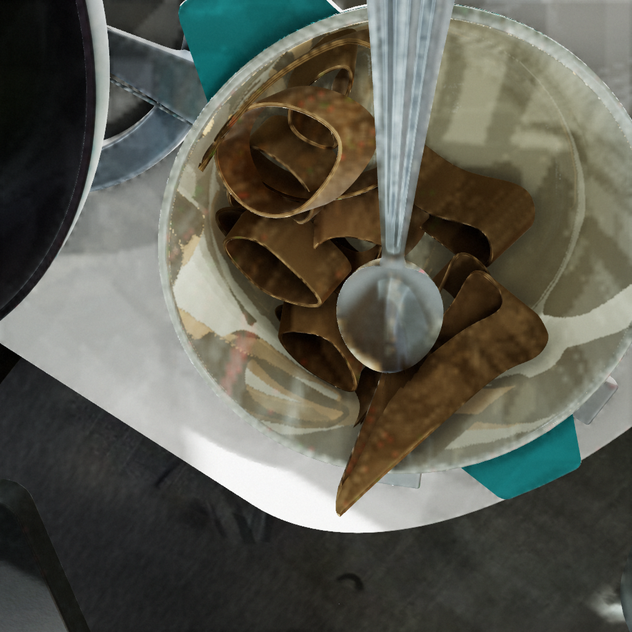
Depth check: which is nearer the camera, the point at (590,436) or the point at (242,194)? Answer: The point at (242,194)
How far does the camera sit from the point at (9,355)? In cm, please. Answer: About 98.7cm
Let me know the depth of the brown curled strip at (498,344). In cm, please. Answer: About 22.8cm
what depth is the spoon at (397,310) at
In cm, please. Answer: About 22.5cm
